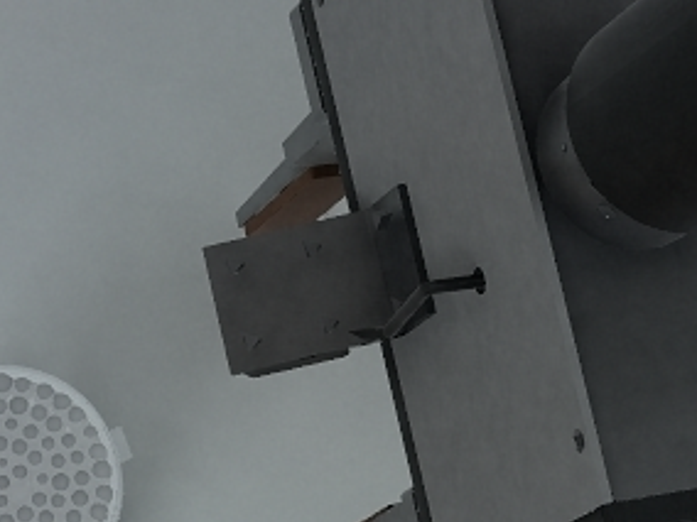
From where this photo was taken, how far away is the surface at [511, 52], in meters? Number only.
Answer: 0.723
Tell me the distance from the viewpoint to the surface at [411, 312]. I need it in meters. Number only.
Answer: 0.748
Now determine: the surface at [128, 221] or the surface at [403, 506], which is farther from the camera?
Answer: surface at [128, 221]
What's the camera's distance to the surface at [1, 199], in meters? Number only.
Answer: 1.015
